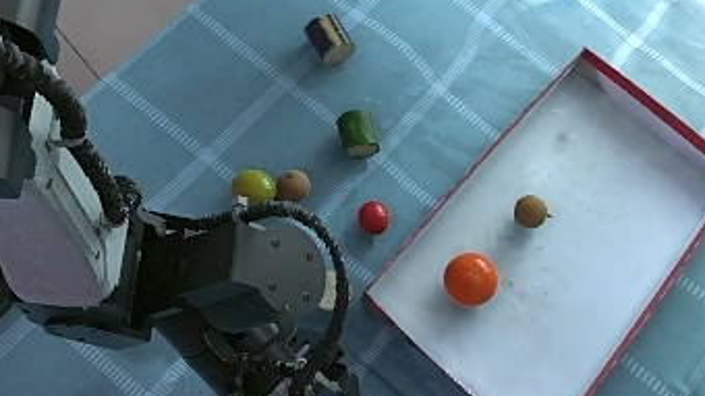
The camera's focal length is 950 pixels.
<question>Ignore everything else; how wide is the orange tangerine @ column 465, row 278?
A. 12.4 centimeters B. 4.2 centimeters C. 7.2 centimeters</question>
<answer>B</answer>
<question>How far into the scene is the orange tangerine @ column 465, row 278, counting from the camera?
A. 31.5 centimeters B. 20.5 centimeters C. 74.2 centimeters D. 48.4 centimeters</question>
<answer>C</answer>
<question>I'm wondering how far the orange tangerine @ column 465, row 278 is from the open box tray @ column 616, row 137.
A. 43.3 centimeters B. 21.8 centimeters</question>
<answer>B</answer>
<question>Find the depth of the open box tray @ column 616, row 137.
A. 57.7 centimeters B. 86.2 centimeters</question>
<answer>B</answer>
